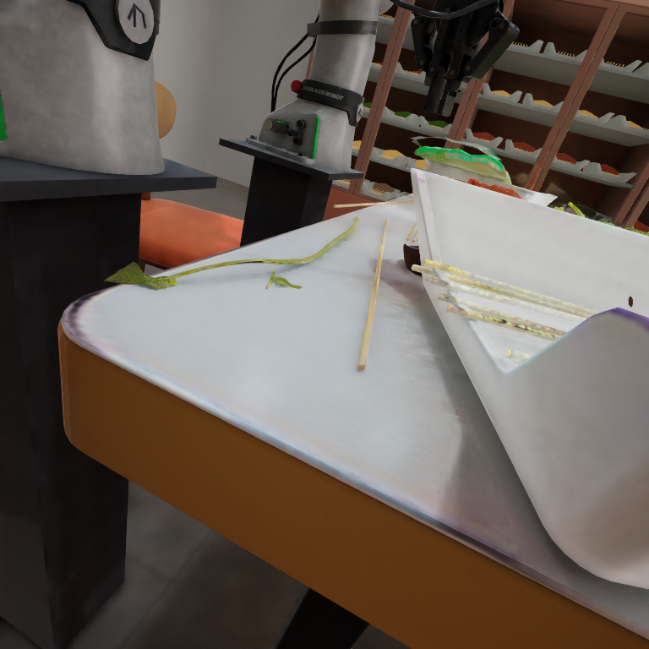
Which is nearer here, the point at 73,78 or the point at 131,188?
the point at 73,78

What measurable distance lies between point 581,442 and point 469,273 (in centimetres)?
14.7

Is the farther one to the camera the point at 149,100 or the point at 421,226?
the point at 149,100

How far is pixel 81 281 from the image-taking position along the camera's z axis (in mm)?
377

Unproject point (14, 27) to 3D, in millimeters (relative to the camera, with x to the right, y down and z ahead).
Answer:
(-201, -193, 256)

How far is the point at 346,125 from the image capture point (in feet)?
2.499

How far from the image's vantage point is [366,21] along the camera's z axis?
0.675 meters

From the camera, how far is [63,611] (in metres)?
0.568

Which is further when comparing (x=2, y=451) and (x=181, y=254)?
(x=181, y=254)

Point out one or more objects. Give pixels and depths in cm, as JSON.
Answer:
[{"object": "beige wooden skewer", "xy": [362, 359], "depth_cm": 15.7}, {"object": "leafy green stalk", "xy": [128, 275], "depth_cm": 17.2}]

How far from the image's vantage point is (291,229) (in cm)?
82.3

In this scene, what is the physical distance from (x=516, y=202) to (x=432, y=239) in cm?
9.0

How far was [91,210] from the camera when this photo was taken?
14.06 inches

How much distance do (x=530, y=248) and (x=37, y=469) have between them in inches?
20.27

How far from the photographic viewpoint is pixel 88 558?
57.3 centimetres

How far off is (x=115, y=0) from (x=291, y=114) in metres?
0.528

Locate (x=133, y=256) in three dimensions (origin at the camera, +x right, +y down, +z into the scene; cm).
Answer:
(-20.7, -7.3, 42.5)

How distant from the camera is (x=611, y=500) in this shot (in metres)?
0.073
